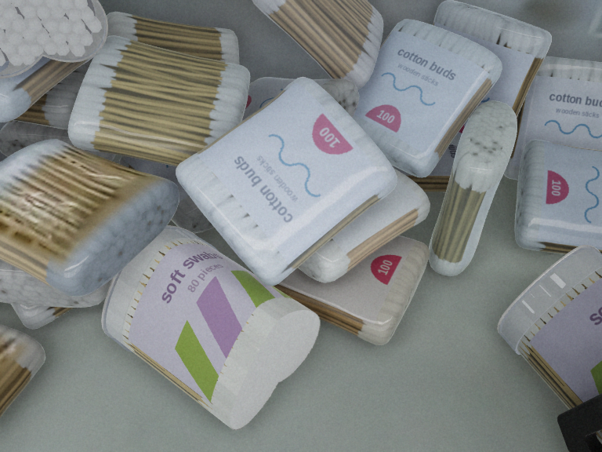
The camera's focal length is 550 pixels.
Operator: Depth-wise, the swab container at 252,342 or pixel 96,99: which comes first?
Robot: The swab container at 252,342.
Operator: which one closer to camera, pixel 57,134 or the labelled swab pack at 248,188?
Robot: The labelled swab pack at 248,188.
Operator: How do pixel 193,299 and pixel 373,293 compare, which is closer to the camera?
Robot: Pixel 193,299.
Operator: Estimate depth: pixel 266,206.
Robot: 22.4 centimetres.
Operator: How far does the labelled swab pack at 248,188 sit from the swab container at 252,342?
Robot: 6.1 centimetres.
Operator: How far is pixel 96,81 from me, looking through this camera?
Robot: 25.3 centimetres.
